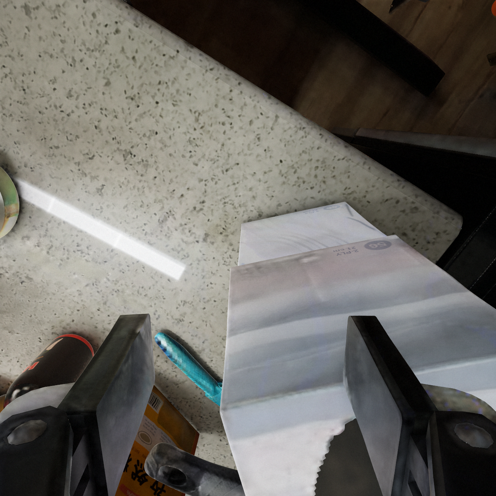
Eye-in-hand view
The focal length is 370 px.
<question>In the end effector's frame, what is the left/right and up/down move toward the teal knife near (171, 348) (cm)?</question>
<answer>8.3 centimetres to the left / 16.8 centimetres down.</answer>
<question>Looking at this wrist-camera photo, should the end effector go up or down to be pointed right at the spot at (476, 160)?</question>
<answer>Up.</answer>
<question>Does the ray from the fingers go within 2.3 centimetres of the spot at (302, 252)? True or false?</question>
<answer>False.</answer>
<question>Would you say the spot at (476, 262) is less than 60 centimetres from the gripper's fingertips? True or false?</question>
<answer>True.</answer>
<question>The spot at (476, 160): left or right of the hand?</question>
<answer>Right.</answer>
<question>How far is it, along the gripper's heading, from the fingertips to the teal knife near (171, 348) (cm)?</question>
<answer>Roughly 25.9 centimetres.</answer>
